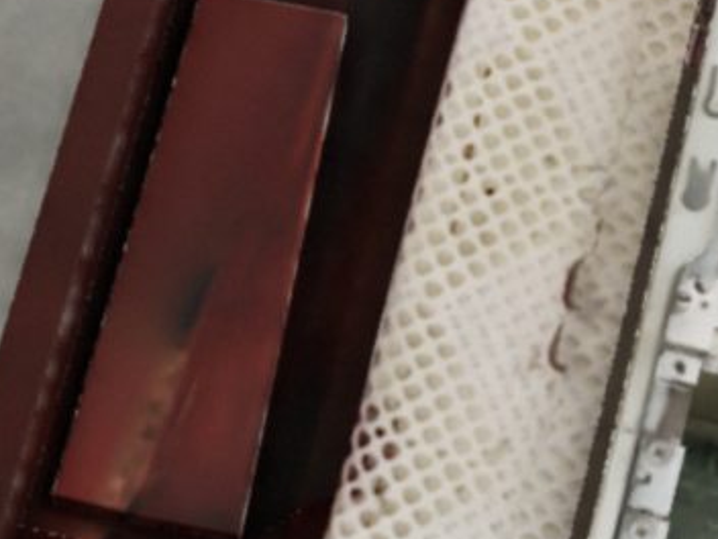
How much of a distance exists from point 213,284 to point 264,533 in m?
0.077

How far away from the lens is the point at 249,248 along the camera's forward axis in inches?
41.06

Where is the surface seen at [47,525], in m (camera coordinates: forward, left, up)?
(1.026, 0.093, -0.077)

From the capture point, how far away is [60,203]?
3.316ft

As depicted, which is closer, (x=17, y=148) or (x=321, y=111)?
(x=321, y=111)

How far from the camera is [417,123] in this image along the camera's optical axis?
1069 millimetres

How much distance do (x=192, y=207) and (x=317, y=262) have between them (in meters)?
0.042

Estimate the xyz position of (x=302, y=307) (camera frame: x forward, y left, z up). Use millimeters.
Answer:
(1050, 17, -12)

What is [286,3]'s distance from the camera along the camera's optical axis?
1080 mm

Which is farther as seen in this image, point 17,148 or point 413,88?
point 17,148

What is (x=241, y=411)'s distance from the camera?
102.7cm

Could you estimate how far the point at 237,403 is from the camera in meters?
1.028

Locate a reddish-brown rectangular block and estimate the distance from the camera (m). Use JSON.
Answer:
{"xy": [215, 176], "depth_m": 1.049}

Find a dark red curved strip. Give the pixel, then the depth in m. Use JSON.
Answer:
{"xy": [300, 529], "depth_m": 1.025}

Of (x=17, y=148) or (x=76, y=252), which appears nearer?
(x=76, y=252)

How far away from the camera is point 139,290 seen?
1.037 m

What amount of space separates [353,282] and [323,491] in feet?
0.218

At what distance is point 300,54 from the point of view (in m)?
1.062

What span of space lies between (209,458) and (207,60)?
127mm
